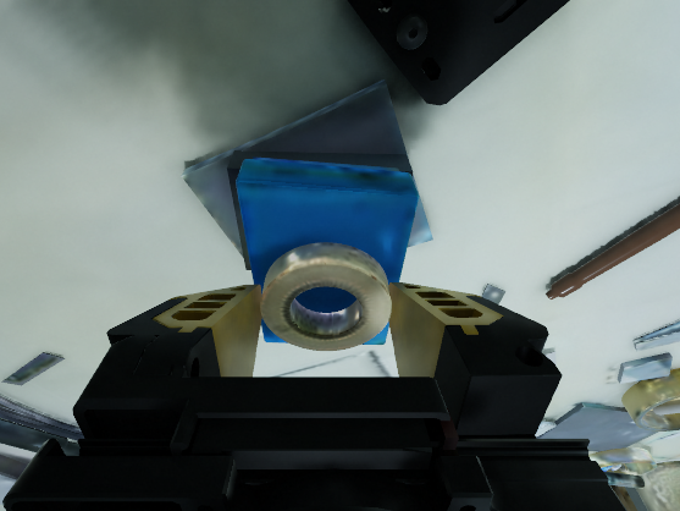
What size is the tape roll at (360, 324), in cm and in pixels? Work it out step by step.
Physical size ≈ 5.1 cm
Edges: (261, 296), (390, 296)
Apparent size = 390 − 261 = 129 px
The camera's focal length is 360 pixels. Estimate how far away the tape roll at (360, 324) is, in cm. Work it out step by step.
Depth = focal length × physical size / apparent size = 360 × 5.1 / 129 = 14.2 cm
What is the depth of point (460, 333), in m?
0.089
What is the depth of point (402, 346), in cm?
13.3
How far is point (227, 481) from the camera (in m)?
0.055
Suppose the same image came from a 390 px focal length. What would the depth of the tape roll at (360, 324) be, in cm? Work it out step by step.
Depth = focal length × physical size / apparent size = 390 × 5.1 / 129 = 15.4 cm
